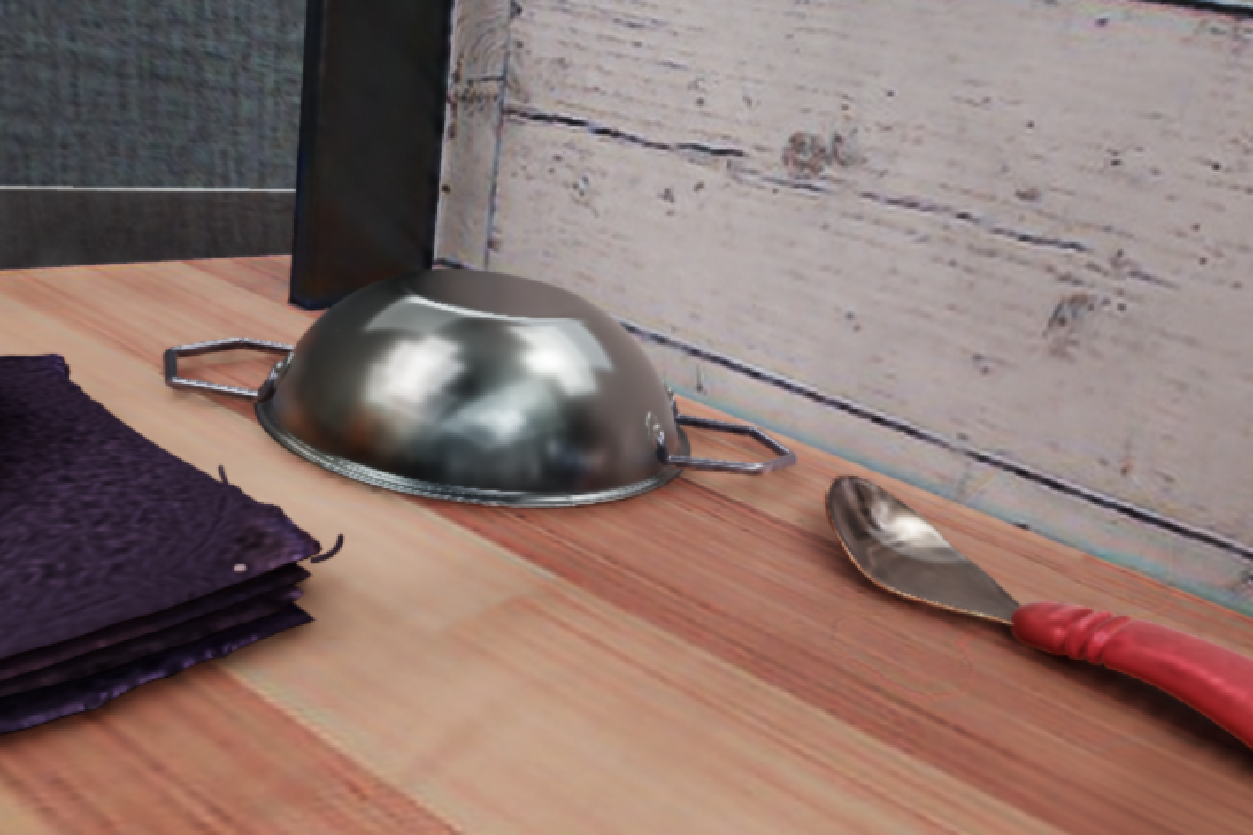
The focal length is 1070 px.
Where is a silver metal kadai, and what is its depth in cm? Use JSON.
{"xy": [370, 374], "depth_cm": 22.1}
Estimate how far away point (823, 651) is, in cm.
19.2
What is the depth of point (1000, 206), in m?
0.251
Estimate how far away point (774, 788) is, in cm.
15.4
